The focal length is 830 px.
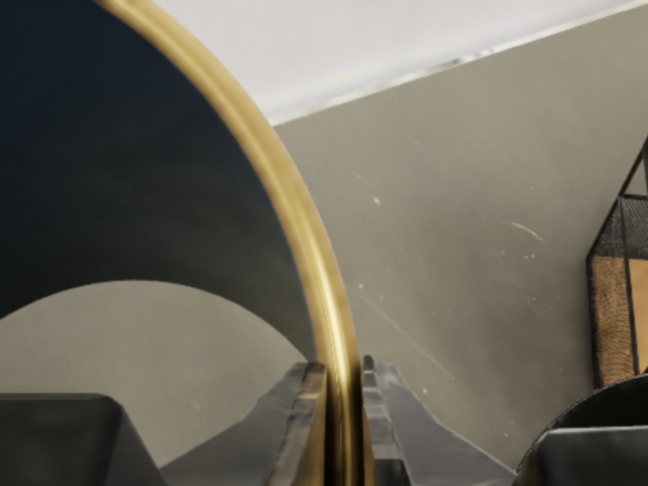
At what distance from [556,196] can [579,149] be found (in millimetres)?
63

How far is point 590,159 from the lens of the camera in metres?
0.783

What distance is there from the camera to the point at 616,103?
2.686ft

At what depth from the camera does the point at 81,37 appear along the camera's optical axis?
7.66 inches

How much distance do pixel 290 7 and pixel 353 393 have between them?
2.130 feet

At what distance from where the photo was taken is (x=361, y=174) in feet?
2.550

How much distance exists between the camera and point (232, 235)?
11.12 inches

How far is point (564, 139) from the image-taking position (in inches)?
31.33

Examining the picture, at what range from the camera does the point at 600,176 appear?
30.43 inches

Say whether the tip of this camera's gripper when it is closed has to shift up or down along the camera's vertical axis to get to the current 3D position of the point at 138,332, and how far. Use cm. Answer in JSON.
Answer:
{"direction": "down", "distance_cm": 5.8}

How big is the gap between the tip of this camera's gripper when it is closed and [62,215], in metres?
0.224

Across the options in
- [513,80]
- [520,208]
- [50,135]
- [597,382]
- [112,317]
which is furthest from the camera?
[513,80]

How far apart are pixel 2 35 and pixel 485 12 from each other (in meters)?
0.708

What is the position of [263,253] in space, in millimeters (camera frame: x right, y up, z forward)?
(-19, -3, 264)

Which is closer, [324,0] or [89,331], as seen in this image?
[89,331]

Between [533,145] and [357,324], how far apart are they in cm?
25.8

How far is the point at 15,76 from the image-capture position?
0.229 m

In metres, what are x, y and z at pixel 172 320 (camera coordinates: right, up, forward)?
(-0.128, -0.065, 0.701)

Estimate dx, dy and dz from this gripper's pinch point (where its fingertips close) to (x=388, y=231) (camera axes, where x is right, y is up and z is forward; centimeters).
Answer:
(5.5, 2.7, 60.9)

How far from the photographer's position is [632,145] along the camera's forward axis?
0.791 m

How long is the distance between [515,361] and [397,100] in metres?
0.293

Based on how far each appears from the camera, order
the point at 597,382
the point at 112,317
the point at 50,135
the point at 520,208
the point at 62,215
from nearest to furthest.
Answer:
the point at 50,135
the point at 62,215
the point at 597,382
the point at 112,317
the point at 520,208

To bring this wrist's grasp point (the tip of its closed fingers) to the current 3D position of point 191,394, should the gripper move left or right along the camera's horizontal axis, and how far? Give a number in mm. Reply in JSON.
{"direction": "left", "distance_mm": 109}

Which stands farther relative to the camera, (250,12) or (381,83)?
(381,83)

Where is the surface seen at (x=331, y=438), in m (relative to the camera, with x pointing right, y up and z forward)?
(0.001, -0.030, 0.128)

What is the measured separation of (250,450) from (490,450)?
585mm

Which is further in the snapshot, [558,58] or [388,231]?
[558,58]
